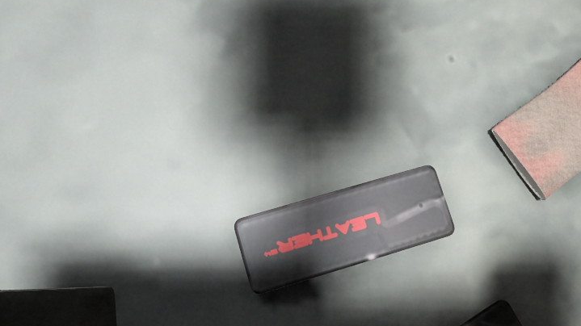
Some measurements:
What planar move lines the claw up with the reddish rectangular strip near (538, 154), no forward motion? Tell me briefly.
Shift 2.6 inches to the right and 0.8 inches up.
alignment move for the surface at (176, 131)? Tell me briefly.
Go 1.9 inches to the left and 1.1 inches up.
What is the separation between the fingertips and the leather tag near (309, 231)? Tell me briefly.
approx 2.5 inches
